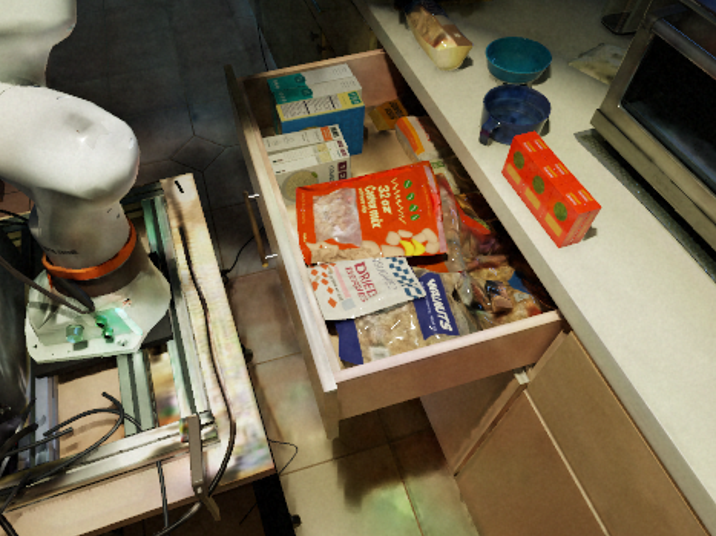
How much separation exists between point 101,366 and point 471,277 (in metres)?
0.63

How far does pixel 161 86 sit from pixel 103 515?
7.493 feet

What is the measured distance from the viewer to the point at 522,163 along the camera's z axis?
2.544ft

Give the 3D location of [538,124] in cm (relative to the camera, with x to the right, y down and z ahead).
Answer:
(28.6, -22.9, 84.2)

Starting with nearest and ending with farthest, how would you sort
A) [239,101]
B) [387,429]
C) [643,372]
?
[643,372], [239,101], [387,429]

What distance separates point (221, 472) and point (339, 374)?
209mm

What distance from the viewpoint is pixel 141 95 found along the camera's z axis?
7.950 feet

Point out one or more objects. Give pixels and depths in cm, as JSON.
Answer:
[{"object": "orange snack bag", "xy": [408, 199], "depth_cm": 95.8}, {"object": "dark blue container", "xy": [497, 114], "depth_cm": 92.0}, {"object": "cabinet door", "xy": [526, 461], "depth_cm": 94.8}, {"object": "red currant boxes", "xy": [535, 172], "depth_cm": 75.0}]

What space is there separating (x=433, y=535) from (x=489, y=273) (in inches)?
32.22

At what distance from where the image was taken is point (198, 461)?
24.87 inches

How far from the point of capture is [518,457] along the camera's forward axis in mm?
973

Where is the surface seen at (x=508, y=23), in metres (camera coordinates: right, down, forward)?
(0.313, -0.514, 1.104)

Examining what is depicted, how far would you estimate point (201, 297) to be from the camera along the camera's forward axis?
0.85m

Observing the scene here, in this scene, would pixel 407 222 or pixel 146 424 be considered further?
pixel 407 222

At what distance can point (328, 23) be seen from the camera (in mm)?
1451

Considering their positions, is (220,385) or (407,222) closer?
(220,385)

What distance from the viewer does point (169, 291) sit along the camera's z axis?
31.46 inches

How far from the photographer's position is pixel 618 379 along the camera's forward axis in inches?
25.77
